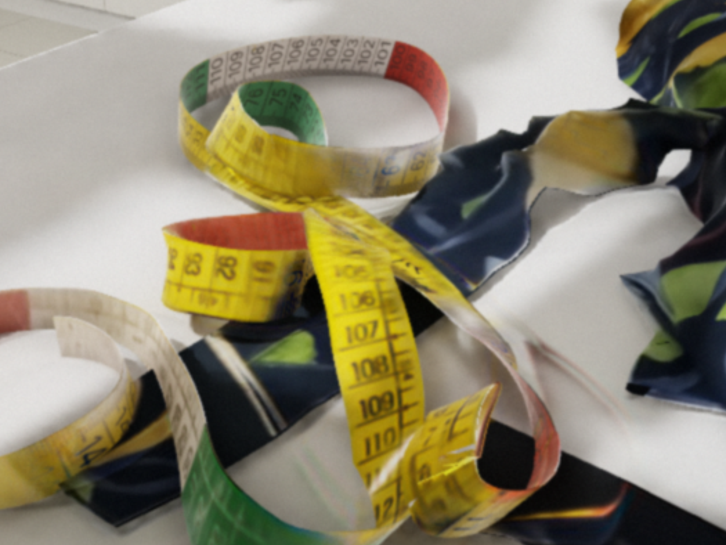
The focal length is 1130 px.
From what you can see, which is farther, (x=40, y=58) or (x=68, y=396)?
(x=40, y=58)

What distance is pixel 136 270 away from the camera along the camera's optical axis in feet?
1.111

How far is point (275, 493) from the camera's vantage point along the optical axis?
25.1cm

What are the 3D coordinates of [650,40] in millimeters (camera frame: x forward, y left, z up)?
(457, -117, 94)

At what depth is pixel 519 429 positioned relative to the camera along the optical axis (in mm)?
268

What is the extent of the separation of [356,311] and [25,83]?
262mm

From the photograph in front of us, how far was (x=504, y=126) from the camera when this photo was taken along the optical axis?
0.424 metres

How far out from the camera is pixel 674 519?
23.8 centimetres

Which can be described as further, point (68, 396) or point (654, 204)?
point (654, 204)

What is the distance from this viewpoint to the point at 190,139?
39.8 cm

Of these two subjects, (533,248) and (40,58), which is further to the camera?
(40,58)

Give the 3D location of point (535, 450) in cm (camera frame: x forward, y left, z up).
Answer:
(25.8, -3.9, -4.0)

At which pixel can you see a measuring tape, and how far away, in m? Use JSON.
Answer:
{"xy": [376, 401], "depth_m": 0.265}

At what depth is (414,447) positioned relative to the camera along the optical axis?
240 millimetres

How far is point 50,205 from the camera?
14.89 inches

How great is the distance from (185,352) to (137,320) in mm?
15

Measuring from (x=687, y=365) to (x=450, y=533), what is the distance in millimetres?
87

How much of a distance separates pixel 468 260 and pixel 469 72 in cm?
16.5
